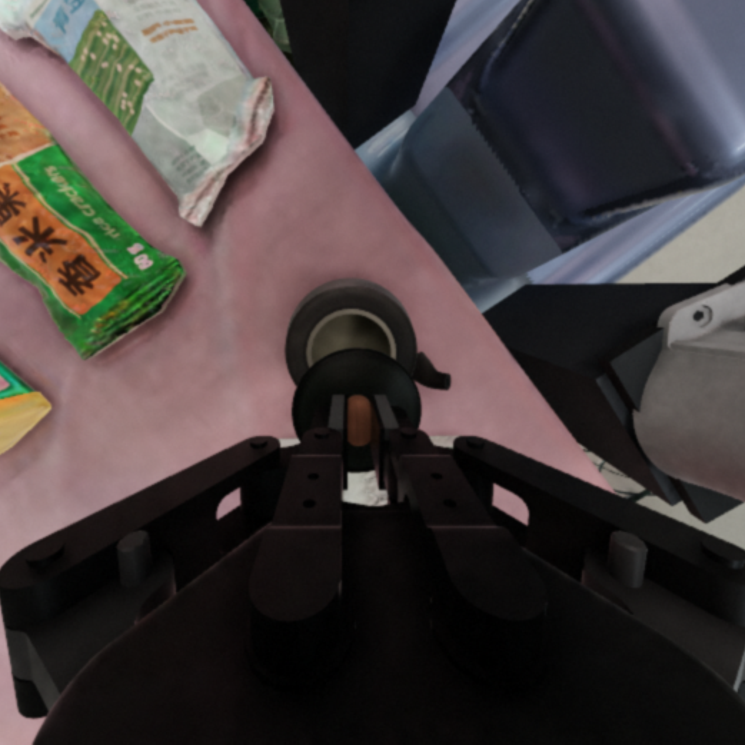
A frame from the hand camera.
is the gripper right of the white snack bag at column 87, row 7
(Y/N) Answer: Y
Teleop question: on the wrist feed, do I drive up or down to aim at the white snack bag at column 87, row 7? Tell me briefly. Answer: Should be up.
The white snack bag at column 87, row 7 is how far from the camera? Round it. Answer in a sentence. Answer: The white snack bag at column 87, row 7 sits about 8 inches away.
